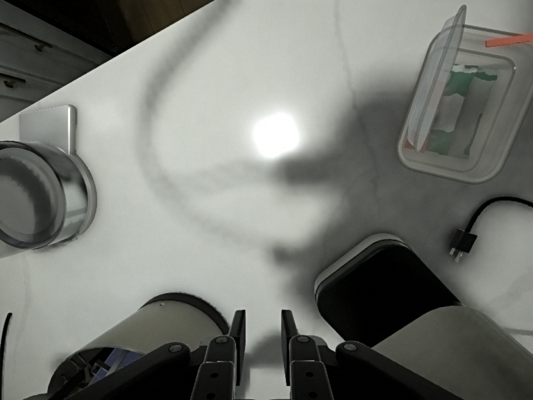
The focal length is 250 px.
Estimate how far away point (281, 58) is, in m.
0.32
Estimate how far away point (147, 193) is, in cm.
37.5
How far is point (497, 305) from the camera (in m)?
0.33
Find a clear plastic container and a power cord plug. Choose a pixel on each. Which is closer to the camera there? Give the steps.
Clear plastic container: at (468, 127), depth ~ 27.6 cm
Power cord plug: at (467, 242), depth ~ 30.7 cm
Compare the depths: 27.6 < 30.7
Closer: clear plastic container
